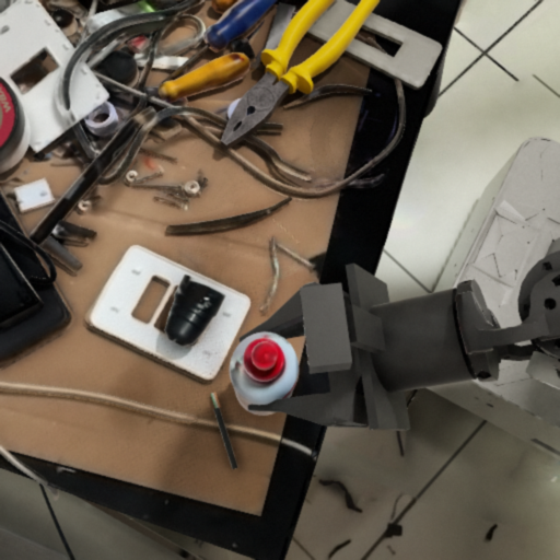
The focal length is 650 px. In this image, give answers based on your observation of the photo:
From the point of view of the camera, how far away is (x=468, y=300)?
1.201 feet

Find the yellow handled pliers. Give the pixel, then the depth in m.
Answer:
[272, 84], 0.607 m

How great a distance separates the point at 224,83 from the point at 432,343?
0.354 metres

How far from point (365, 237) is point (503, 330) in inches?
10.14

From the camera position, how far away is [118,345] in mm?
549

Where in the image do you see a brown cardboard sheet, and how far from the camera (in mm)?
(138, 443), 527 mm

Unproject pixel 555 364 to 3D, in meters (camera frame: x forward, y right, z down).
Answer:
(0.359, 0.152, 0.047)

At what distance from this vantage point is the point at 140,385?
0.541 m

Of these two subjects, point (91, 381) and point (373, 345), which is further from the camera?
point (91, 381)

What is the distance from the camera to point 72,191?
0.570 m

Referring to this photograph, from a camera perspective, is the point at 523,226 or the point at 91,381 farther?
the point at 523,226

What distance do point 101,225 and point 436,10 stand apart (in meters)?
0.404

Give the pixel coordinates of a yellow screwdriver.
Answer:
[194,85]

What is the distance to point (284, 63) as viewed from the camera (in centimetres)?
60.7

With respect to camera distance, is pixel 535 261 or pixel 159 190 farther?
pixel 535 261

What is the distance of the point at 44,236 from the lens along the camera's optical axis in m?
0.563

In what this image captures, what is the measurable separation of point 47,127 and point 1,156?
0.175ft

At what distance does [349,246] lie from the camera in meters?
0.589

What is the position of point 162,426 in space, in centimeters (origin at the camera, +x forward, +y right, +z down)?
(53.2, -9.6, 11.9)

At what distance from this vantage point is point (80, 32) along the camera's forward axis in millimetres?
635
